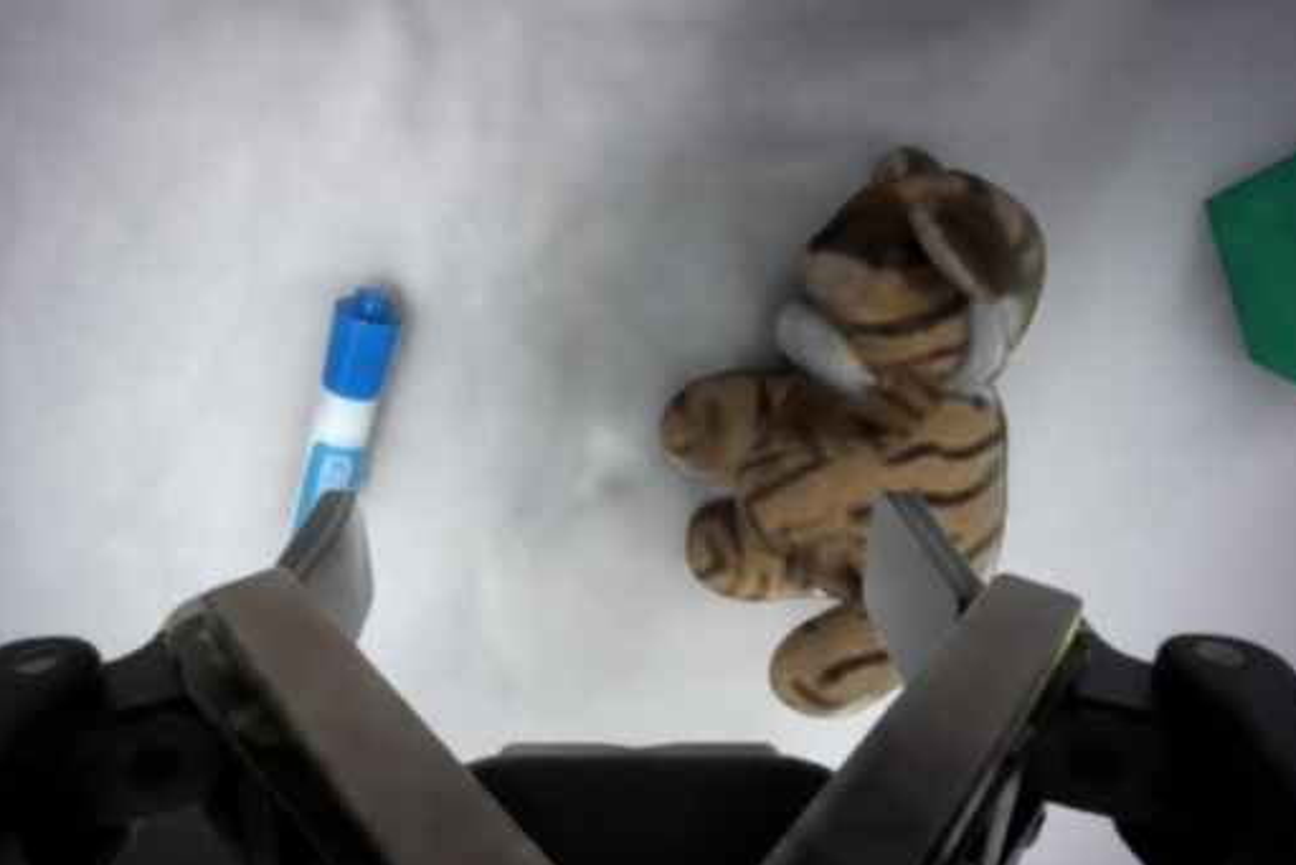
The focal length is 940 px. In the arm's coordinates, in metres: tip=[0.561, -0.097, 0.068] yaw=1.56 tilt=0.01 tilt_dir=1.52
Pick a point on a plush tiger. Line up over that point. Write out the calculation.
Plush tiger: pixel (967, 290)
Where the gripper would land: (607, 330)
Gap right in the picture ~ 0.076 m
Gap up in the picture ~ 0.028 m
Picture right, in the arm's axes = (cos(yaw), sin(yaw)) = (cos(1.56), sin(1.56)) = (0.011, 1.000)
Picture up, in the arm's axes = (-sin(yaw), cos(yaw)) = (-1.000, 0.011)
Move = gap right * picture right + gap up * picture up = 0.076 * (0.011, 1.000) + 0.028 * (-1.000, 0.011) = (-0.027, 0.076) m
Goal = tip + move = (0.561, -0.097) + (-0.027, 0.076) = (0.534, -0.021) m
Distance to move = sqrt((-0.027)**2 + 0.076**2) = 0.081 m
Lined up already (within 0.02 m)? 0.081 >= 0.02, so no
